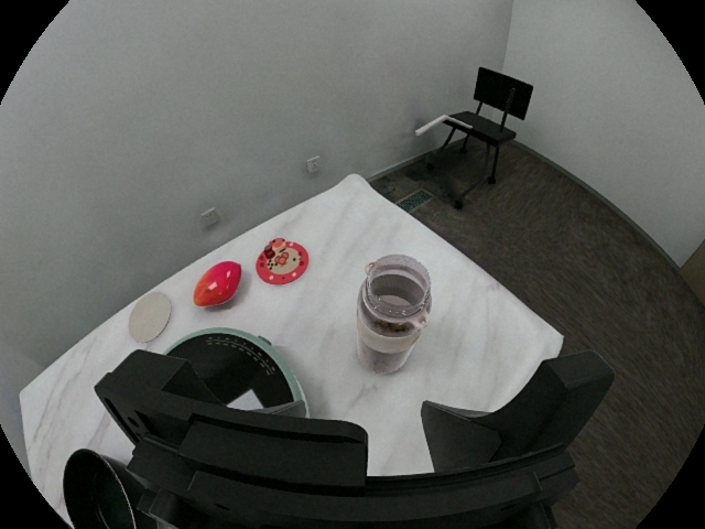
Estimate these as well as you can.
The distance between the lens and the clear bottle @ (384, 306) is 242 millimeters.
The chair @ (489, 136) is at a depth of 1559 millimeters.
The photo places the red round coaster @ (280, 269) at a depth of 511 millimeters.
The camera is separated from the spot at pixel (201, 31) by 635 millimeters.
